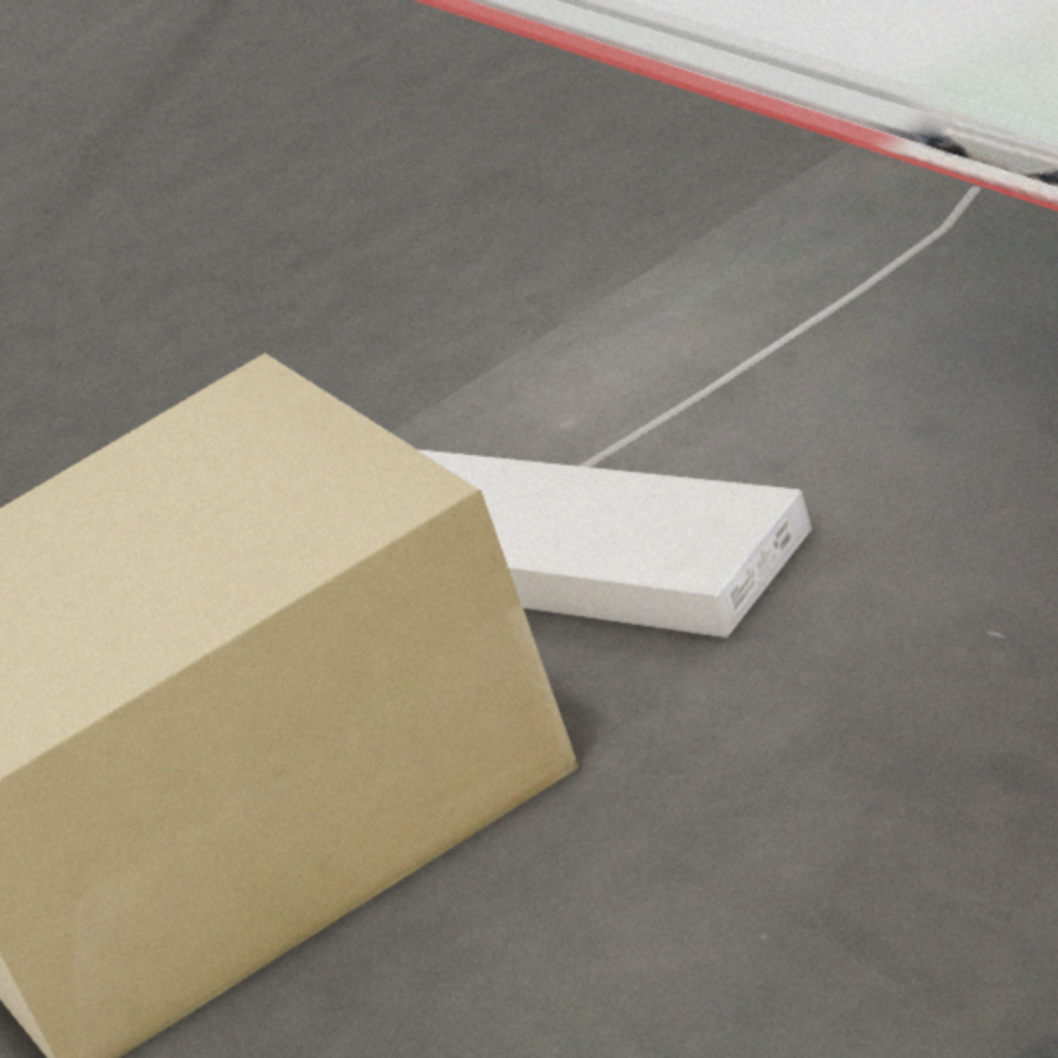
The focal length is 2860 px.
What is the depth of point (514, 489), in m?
2.58
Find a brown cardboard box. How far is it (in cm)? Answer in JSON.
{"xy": [130, 837], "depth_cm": 215.0}
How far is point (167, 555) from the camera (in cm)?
224.0
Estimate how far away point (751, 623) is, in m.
2.38
